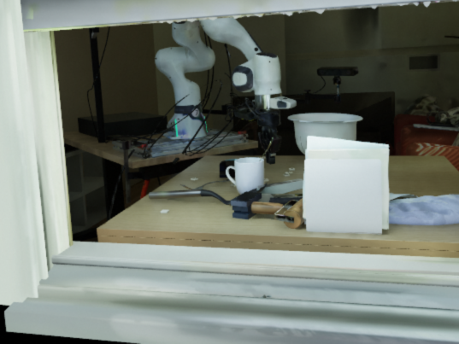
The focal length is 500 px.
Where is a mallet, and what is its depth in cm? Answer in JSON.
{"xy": [250, 202], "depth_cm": 118.6}
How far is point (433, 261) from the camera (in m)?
0.97
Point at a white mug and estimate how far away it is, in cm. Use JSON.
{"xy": [250, 170], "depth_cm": 134.5}
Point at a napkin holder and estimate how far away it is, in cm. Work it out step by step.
Location: (358, 190)
Opposite edges: (305, 196), (381, 196)
Size in pixels = 381 - 305 = 76 px
Physical size ≈ 15.7 cm
Distance from the camera = focal length * physical size / size in pixels = 500 * 15.7 / 76 = 103.3 cm
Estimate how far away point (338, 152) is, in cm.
103.6
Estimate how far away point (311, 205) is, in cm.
106.9
